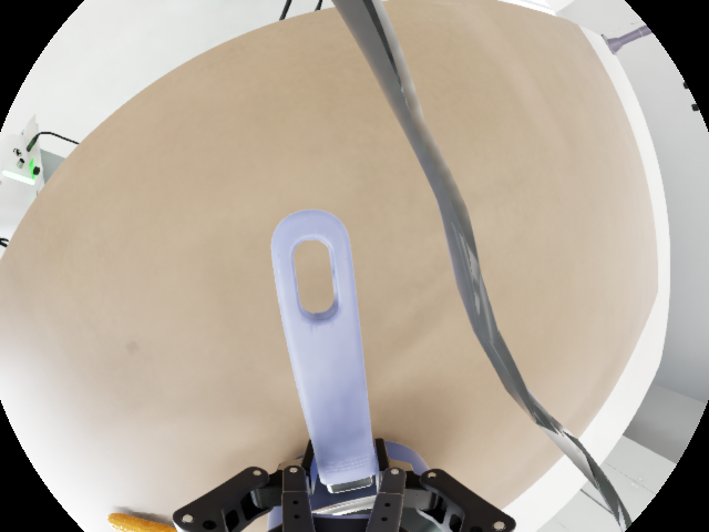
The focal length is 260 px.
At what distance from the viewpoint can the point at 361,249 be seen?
7.58 inches

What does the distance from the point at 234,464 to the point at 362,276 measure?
0.727 feet

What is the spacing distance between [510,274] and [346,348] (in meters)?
0.206

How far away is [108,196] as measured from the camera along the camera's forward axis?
14.3 centimetres

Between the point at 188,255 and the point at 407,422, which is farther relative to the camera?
the point at 407,422

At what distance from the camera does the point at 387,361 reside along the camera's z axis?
0.204 m

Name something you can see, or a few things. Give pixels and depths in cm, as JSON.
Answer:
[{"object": "blue pot", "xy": [324, 384], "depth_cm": 9.4}]

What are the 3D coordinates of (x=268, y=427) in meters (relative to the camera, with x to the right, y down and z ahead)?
(-0.074, 0.139, 0.187)

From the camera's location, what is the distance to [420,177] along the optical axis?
0.198 metres

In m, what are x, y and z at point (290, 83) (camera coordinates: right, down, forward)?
(-0.051, -0.146, 0.170)

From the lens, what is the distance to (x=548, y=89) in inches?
9.12

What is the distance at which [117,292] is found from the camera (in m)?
0.152

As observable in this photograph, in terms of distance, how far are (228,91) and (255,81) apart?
0.023m

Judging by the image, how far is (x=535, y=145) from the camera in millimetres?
226

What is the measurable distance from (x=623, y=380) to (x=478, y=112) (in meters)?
0.752

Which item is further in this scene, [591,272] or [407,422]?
[591,272]

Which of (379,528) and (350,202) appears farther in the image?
(350,202)

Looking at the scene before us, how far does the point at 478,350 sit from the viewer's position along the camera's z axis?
225 mm
